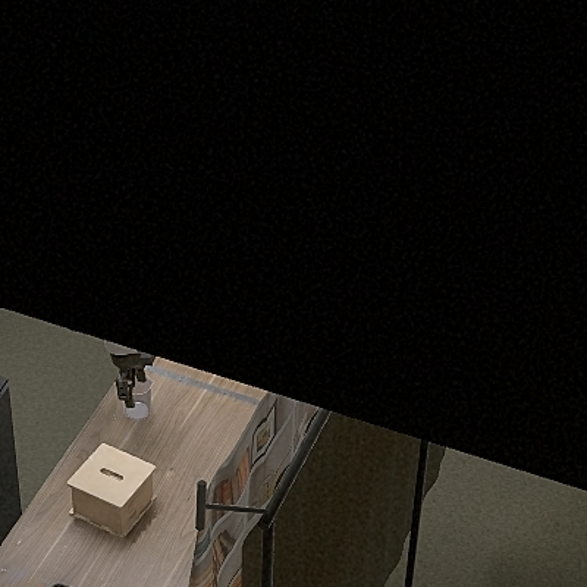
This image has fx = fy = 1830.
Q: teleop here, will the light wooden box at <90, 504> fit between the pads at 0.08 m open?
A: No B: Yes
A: A
